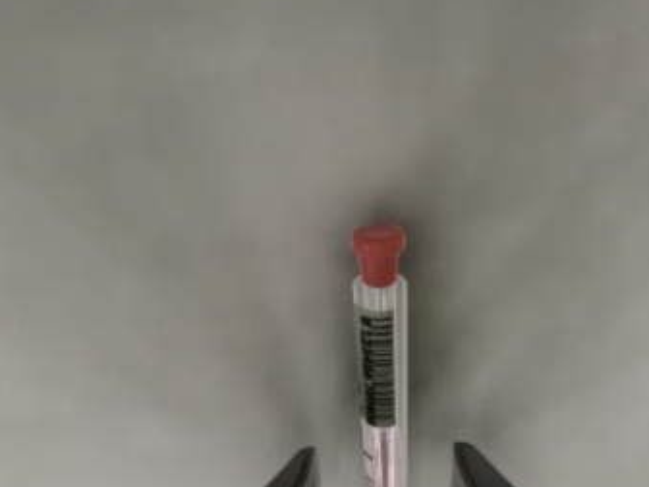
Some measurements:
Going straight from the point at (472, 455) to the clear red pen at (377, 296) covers 40mm.
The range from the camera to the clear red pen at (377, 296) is 71mm.
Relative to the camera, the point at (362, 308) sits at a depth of 73mm.
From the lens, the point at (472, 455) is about 77mm away.
